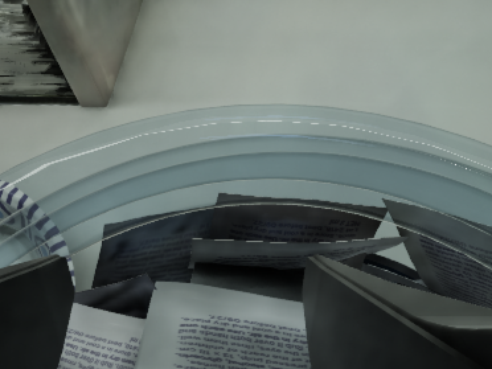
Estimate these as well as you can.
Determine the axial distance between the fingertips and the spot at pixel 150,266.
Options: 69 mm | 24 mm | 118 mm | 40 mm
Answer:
40 mm
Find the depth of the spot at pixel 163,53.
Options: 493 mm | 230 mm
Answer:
493 mm
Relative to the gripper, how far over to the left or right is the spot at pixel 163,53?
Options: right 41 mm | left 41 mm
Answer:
left 41 mm
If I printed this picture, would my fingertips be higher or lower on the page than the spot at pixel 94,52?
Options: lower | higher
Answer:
lower
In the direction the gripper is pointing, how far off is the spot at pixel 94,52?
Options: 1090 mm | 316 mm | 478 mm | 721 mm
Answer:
316 mm
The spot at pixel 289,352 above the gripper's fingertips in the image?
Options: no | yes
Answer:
no
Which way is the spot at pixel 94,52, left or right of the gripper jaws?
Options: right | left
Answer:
left
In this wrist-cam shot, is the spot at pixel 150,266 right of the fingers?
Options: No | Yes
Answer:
No
